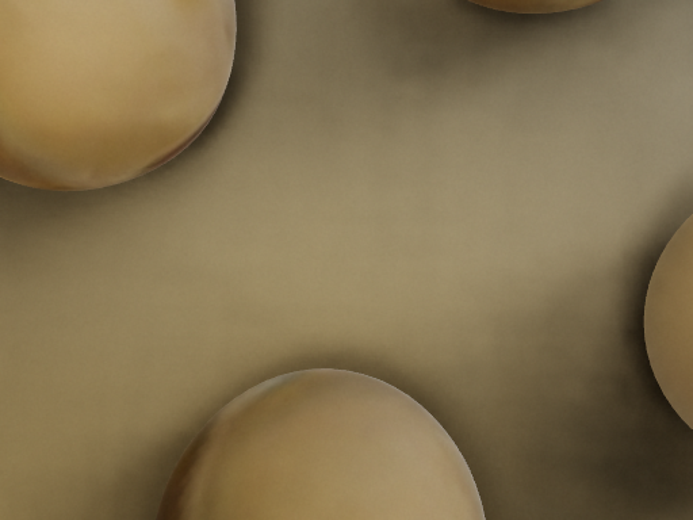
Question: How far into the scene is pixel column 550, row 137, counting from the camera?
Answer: The image puts pixel column 550, row 137 at a depth of 158 mm.

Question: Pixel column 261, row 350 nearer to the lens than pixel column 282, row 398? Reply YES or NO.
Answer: NO.

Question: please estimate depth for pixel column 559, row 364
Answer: From the viewpoint of this photo, pixel column 559, row 364 is 152 mm away.

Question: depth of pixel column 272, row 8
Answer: The camera is separated from pixel column 272, row 8 by 161 mm.

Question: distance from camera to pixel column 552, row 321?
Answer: The image puts pixel column 552, row 321 at a depth of 153 mm.

